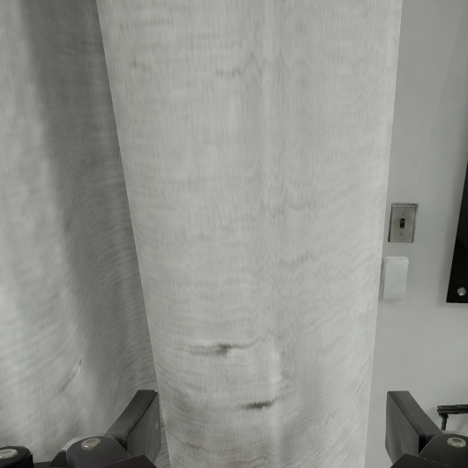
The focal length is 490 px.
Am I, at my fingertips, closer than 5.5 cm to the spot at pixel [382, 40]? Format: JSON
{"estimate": false}

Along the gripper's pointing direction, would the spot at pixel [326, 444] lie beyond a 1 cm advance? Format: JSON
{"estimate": true}

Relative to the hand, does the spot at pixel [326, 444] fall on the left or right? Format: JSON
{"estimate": "right"}

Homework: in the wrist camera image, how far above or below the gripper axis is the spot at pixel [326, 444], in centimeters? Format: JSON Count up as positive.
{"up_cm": -2.9}

